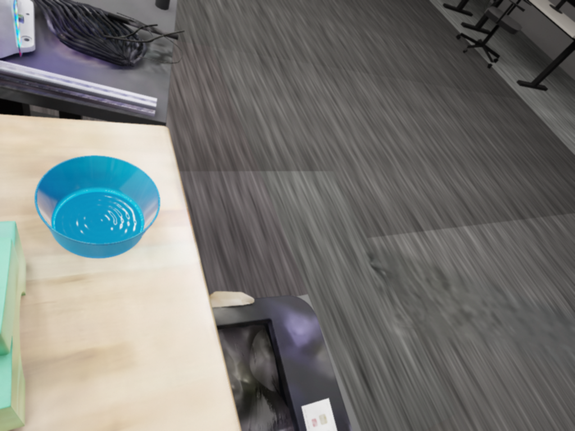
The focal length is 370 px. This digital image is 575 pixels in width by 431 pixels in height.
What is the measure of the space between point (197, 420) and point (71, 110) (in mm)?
587

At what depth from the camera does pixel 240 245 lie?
5.562 ft

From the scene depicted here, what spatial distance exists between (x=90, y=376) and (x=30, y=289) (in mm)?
106

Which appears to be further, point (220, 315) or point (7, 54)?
point (220, 315)

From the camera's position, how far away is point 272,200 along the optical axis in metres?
1.938

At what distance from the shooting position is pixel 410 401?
1.567 meters

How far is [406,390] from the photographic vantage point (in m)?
1.589

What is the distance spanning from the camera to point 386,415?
1.490 meters

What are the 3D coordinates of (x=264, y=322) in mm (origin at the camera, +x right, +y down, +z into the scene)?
(-57, 268, 940)

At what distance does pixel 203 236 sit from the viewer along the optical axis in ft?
5.405

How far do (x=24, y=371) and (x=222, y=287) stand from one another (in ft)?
4.018

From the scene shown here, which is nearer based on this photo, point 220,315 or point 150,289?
point 150,289

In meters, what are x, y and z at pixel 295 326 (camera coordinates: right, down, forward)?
(0.019, 0.281, 0.944)

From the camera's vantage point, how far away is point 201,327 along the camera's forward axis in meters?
0.409

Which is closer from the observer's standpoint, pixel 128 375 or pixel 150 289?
pixel 128 375

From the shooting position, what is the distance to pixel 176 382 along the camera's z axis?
1.206 feet

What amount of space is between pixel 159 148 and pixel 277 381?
63.3 centimetres
